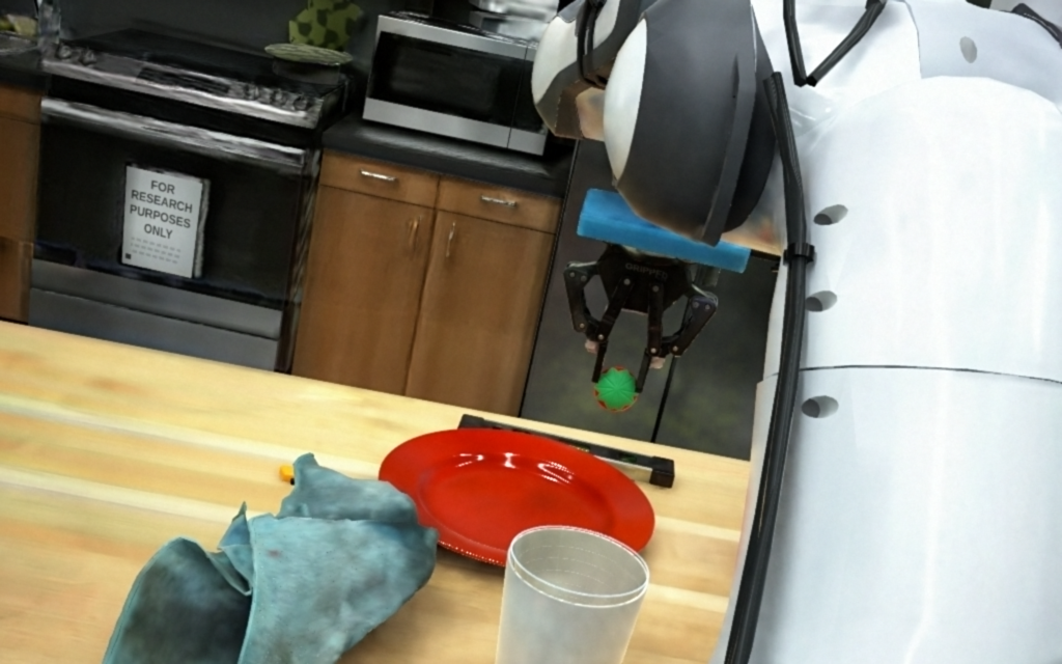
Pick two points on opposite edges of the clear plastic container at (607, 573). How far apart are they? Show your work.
Actual span ≈ 9.7 cm
Edges: (510, 548), (646, 582)
Apparent span = sqrt((646 - 510)^2 + (582 - 548)^2) = 140 px
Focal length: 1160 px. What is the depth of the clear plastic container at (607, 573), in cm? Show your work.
Distance from the camera = focal length * actual span / apparent span = 1160 * 9.7 / 140 = 80.4 cm
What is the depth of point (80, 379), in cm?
118.5
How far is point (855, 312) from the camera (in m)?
0.351
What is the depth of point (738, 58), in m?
0.427
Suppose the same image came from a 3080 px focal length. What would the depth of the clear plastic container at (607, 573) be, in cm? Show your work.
Distance from the camera = focal length * actual span / apparent span = 3080 * 9.7 / 140 = 213.4 cm
